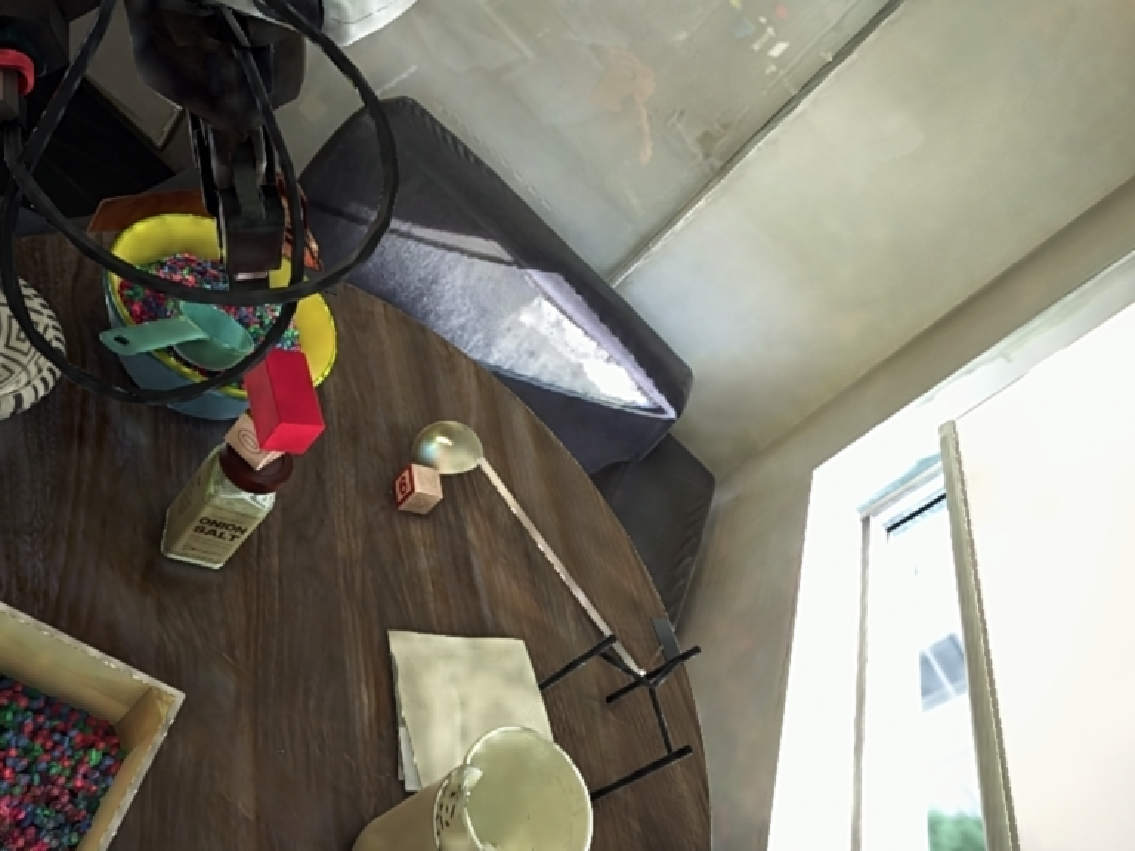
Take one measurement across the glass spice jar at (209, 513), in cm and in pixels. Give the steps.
Actual span ≈ 5.3 cm
Edge pixels: (183, 490), (242, 542)
Span in the image = √((242 − 183)² + (542 − 490)²) = 79 px
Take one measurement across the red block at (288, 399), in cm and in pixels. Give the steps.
Actual span ≈ 4.0 cm
Edge pixels: (249, 408), (315, 394)
Span in the image = √((315 − 249)² + (408 − 394)²) = 67 px
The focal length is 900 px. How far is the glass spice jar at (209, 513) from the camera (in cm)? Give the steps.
Depth = focal length × actual span ÷ span in the image = 900 × 5.3 ÷ 79 = 60.4 cm
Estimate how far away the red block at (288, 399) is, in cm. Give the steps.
Depth = focal length × actual span ÷ span in the image = 900 × 4.0 ÷ 67 = 53.7 cm
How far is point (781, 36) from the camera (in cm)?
184.0
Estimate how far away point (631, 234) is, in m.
2.128
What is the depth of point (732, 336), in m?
2.173
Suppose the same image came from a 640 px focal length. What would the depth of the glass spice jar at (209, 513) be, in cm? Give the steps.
Depth = focal length × actual span ÷ span in the image = 640 × 5.3 ÷ 79 = 42.9 cm
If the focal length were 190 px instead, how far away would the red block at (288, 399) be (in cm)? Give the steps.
Depth = focal length × actual span ÷ span in the image = 190 × 4.0 ÷ 67 = 11.3 cm
